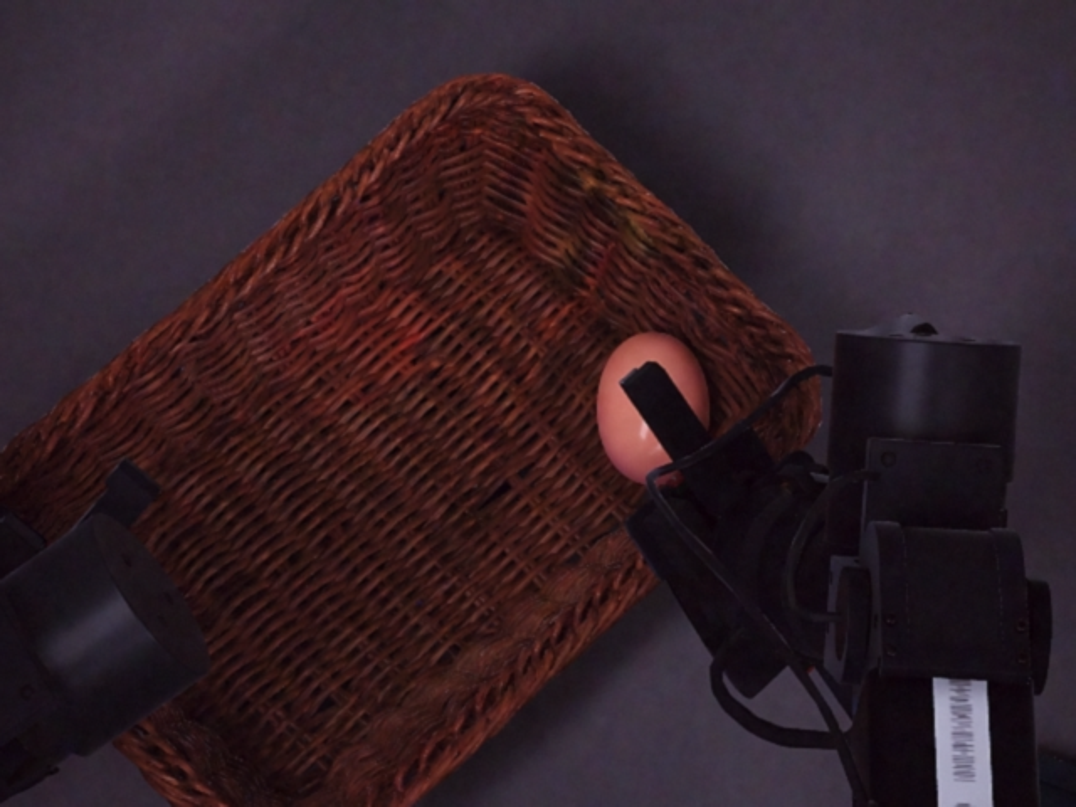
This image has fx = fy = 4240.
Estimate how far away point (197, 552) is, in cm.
157.5
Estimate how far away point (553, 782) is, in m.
1.593
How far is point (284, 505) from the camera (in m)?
1.588
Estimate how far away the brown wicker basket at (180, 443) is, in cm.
159.3
